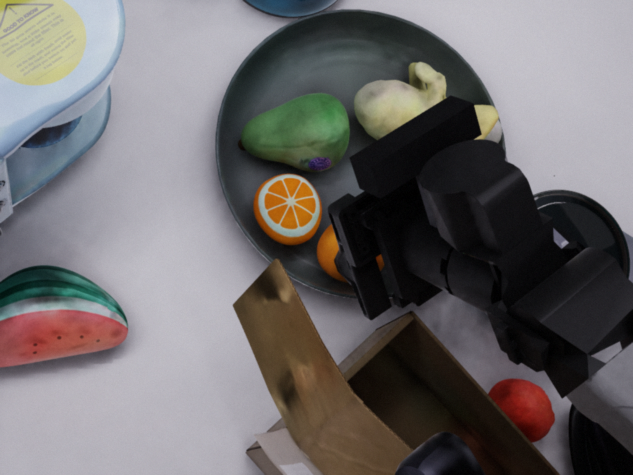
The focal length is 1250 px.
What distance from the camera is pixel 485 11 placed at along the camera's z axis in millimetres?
1127

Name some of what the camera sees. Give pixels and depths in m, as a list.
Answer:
- green toy food [280, 131]: 1.012 m

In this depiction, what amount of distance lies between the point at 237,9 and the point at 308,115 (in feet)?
0.46

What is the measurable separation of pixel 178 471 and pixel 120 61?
1.122 ft

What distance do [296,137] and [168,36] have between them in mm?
152

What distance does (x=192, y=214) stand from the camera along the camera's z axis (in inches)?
40.84

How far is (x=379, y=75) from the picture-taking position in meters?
1.09

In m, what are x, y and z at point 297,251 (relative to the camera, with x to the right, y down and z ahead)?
(-0.016, 0.012, 1.042)

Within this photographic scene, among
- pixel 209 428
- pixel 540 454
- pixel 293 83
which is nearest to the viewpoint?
pixel 540 454

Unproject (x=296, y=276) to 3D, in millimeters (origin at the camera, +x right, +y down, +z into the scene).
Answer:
(-16, 31, 1002)

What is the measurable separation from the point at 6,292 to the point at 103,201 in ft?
0.40

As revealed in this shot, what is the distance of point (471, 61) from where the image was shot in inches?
43.89

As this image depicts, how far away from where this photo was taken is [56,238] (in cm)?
101.1

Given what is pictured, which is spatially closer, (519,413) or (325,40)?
(519,413)

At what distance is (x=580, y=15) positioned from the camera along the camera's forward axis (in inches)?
45.09

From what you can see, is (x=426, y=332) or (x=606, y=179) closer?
(x=426, y=332)

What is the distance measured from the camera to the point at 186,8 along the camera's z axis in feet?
3.52

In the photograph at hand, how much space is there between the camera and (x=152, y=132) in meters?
1.04
